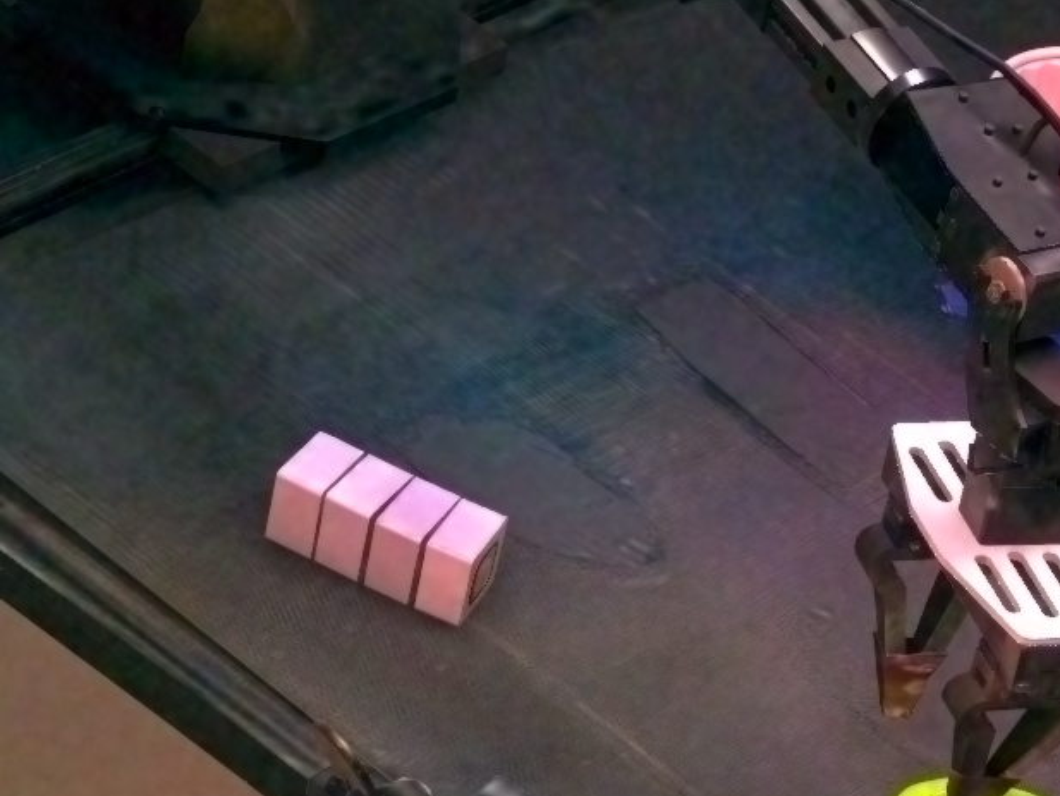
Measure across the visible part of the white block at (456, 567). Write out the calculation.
Physical span ≈ 5.0 cm
Opposite edges: (436, 618), (482, 507)
Apparent span = √((482 - 436)² + (618 - 507)²) = 120 px
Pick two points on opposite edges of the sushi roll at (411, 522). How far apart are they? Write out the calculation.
Physical span ≈ 5.1 cm
Opposite edges: (380, 592), (430, 483)
Apparent span = √((430 - 380)² + (592 - 483)²) = 120 px
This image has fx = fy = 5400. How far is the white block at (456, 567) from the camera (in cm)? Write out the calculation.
Depth = focal length × physical span / apparent span = 5400 × 5.0 / 120 = 225.0 cm
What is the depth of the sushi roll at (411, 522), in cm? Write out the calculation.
Depth = focal length × physical span / apparent span = 5400 × 5.1 / 120 = 229.5 cm
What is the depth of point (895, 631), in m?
2.187
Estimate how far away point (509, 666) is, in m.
2.251
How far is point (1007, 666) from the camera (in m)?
2.076
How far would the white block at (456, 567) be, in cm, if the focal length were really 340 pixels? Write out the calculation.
Depth = focal length × physical span / apparent span = 340 × 5.0 / 120 = 14.2 cm
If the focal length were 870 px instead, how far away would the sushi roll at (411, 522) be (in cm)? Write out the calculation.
Depth = focal length × physical span / apparent span = 870 × 5.1 / 120 = 37.0 cm
